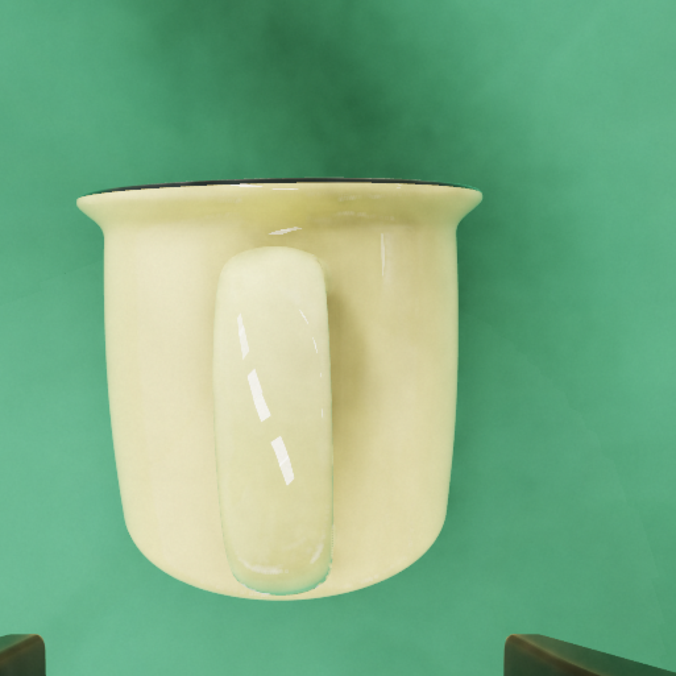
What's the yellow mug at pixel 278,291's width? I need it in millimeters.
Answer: 77 millimeters
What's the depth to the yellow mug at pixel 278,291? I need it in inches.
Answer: 3.1 inches
